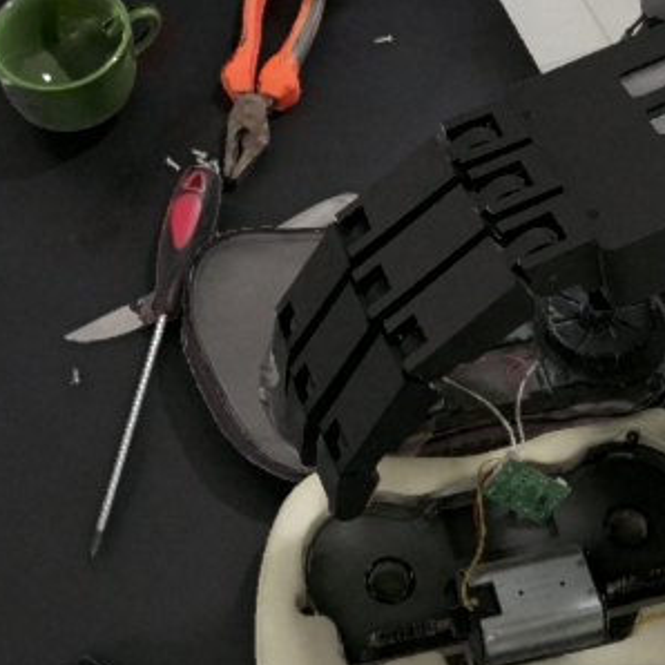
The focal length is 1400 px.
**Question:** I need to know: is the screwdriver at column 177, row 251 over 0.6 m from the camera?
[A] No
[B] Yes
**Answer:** [B] Yes

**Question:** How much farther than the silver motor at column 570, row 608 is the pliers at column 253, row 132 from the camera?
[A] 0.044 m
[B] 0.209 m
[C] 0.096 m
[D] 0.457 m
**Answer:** [B] 0.209 m

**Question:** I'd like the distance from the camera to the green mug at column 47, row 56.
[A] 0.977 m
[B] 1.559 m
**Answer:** [A] 0.977 m

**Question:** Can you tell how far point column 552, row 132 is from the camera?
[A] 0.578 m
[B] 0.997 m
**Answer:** [A] 0.578 m

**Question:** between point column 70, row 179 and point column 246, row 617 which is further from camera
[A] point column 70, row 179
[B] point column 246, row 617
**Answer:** [A] point column 70, row 179

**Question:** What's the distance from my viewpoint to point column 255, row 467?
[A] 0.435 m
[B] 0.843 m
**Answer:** [B] 0.843 m

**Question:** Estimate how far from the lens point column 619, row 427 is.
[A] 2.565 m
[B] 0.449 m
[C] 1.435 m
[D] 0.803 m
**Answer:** [D] 0.803 m

